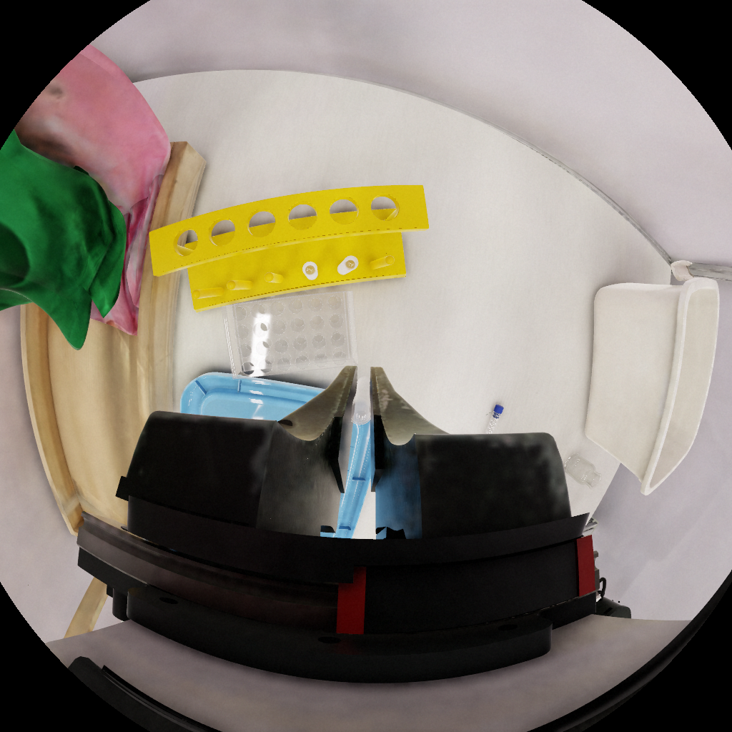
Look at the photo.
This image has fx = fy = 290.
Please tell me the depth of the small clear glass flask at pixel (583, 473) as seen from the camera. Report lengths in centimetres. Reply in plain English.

The photo places the small clear glass flask at pixel (583, 473) at a depth of 39.9 cm.

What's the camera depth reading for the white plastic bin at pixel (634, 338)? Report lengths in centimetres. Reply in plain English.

The z-distance from the camera to the white plastic bin at pixel (634, 338) is 29.3 cm.

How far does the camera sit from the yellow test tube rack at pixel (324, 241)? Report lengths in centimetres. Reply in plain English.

The z-distance from the camera to the yellow test tube rack at pixel (324, 241) is 27.7 cm.

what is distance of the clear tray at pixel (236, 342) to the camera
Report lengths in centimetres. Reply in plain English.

As far as I can tell, the clear tray at pixel (236, 342) is 27.1 cm from the camera.

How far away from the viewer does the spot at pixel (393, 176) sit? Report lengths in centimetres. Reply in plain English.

The spot at pixel (393, 176) has a depth from the camera of 28.3 cm.

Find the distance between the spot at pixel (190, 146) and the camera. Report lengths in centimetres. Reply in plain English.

From the lens, the spot at pixel (190, 146) is about 19.6 cm away.

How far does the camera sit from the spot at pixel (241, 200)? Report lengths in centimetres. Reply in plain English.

The distance from the camera to the spot at pixel (241, 200) is 26.3 cm.

